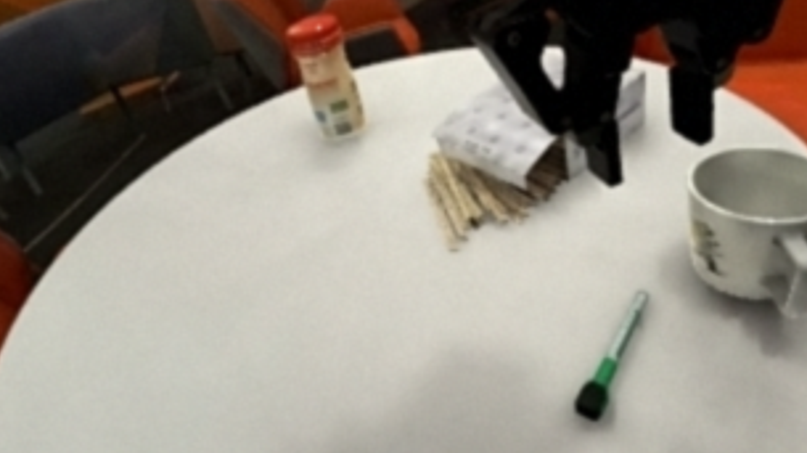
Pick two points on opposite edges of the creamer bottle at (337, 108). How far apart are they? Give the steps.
Physical span ≈ 13.3 cm
Opposite edges: (321, 55), (347, 140)
Span in pixels = √((347 − 321)² + (140 − 55)²) = 89 px
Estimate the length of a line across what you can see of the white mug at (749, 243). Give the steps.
Physical span ≈ 11.9 cm
Opposite edges: (735, 296), (776, 148)
Span in pixels = √((776 − 735)² + (296 − 148)²) = 154 px
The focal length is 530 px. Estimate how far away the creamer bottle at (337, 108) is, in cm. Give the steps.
Depth = focal length × physical span ÷ span in pixels = 530 × 13.3 ÷ 89 = 79.2 cm
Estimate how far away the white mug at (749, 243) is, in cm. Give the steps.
Depth = focal length × physical span ÷ span in pixels = 530 × 11.9 ÷ 154 = 41.0 cm
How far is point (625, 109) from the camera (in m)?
0.60
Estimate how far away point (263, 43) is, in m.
1.75
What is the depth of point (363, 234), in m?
0.61
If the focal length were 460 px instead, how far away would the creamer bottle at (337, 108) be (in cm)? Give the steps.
Depth = focal length × physical span ÷ span in pixels = 460 × 13.3 ÷ 89 = 68.7 cm
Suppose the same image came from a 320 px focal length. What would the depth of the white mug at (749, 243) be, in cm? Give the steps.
Depth = focal length × physical span ÷ span in pixels = 320 × 11.9 ÷ 154 = 24.7 cm
